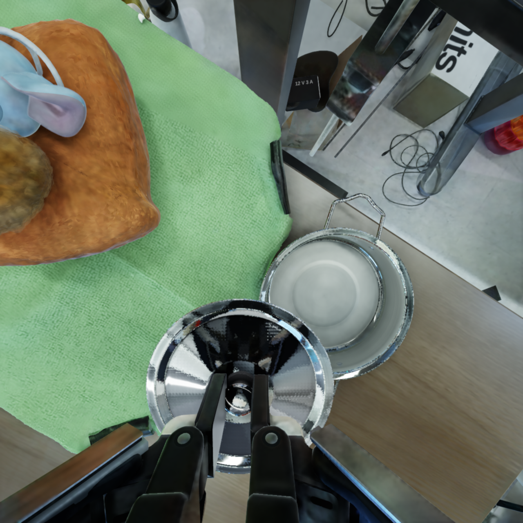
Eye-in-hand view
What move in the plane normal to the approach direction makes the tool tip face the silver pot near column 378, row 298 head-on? right by 10.0 cm / up by 2.9 cm
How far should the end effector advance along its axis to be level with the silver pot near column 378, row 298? 6.9 cm
